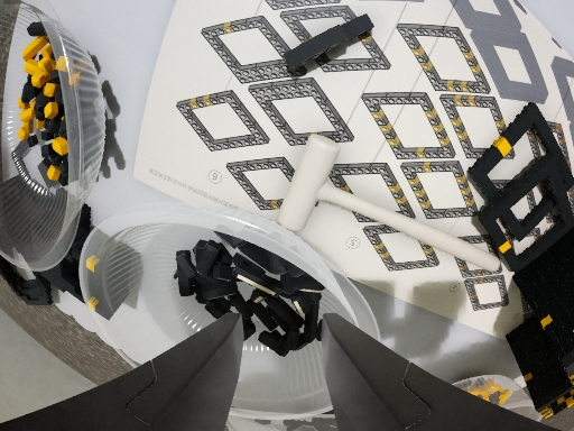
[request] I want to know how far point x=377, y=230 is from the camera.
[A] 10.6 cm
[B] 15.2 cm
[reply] B
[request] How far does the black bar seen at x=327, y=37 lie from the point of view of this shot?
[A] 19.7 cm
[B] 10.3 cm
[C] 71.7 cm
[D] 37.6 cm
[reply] B
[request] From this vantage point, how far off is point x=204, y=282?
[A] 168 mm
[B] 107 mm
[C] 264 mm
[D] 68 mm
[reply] A
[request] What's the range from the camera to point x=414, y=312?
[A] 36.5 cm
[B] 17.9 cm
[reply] B
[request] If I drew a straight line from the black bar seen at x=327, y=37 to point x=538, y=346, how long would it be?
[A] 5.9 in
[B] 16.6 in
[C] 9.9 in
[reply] C
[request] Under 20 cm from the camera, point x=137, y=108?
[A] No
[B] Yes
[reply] B
